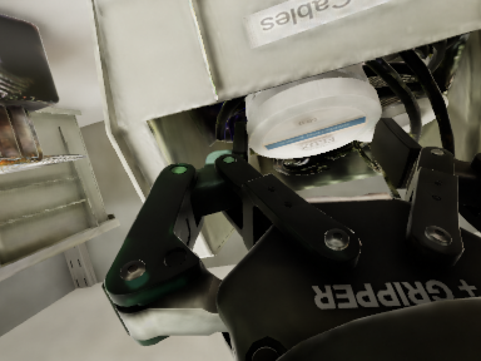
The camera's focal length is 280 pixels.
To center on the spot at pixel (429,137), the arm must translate right.
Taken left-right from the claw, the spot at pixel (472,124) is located 111 mm to the right.
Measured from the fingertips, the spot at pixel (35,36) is 182 mm away.
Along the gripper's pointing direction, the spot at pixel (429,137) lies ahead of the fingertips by 74 mm.
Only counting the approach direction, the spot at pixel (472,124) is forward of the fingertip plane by 16 mm.
